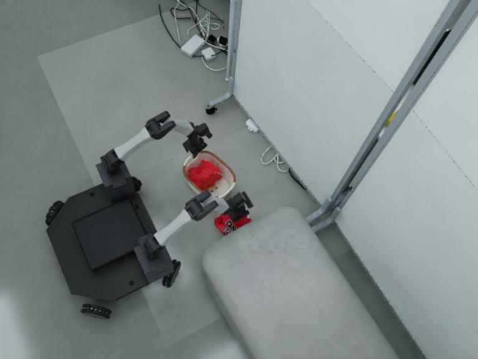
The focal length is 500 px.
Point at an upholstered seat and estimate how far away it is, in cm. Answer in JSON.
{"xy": [313, 297], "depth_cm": 236.3}
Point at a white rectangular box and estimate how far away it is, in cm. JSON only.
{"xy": [188, 48], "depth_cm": 337.7}
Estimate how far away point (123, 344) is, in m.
2.59
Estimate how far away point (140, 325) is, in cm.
263.6
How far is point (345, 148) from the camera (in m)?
2.35
